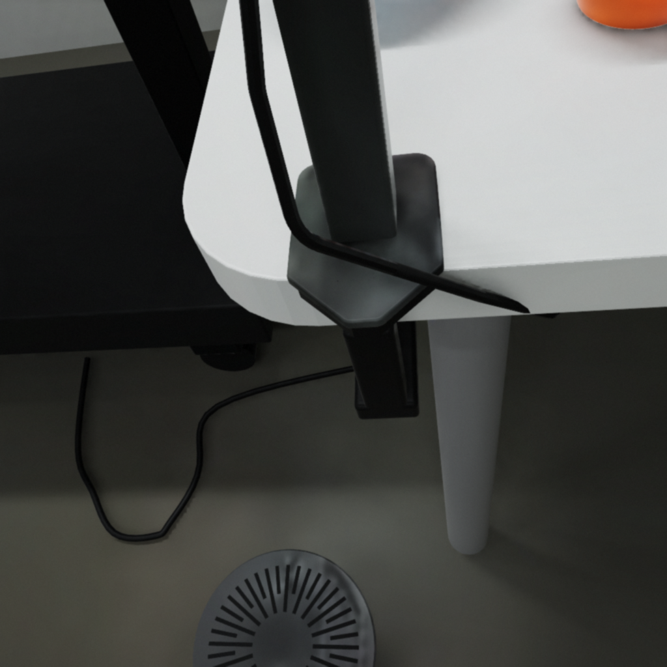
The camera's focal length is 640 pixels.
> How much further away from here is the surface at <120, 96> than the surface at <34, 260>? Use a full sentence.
The depth of the surface at <120, 96> minus the depth of the surface at <34, 260> comes out to 17.2 centimetres.
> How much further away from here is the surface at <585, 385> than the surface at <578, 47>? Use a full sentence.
The depth of the surface at <585, 385> minus the depth of the surface at <578, 47> comes out to 62.3 centimetres.
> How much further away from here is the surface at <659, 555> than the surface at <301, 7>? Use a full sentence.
The depth of the surface at <659, 555> minus the depth of the surface at <301, 7> comes out to 59.8 centimetres.
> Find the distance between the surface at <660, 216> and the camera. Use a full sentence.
Looking through the camera, the surface at <660, 216> is about 19.2 centimetres away.
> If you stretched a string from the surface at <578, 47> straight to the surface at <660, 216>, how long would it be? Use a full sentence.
Going straight from the surface at <578, 47> to the surface at <660, 216> covers 8.5 centimetres.
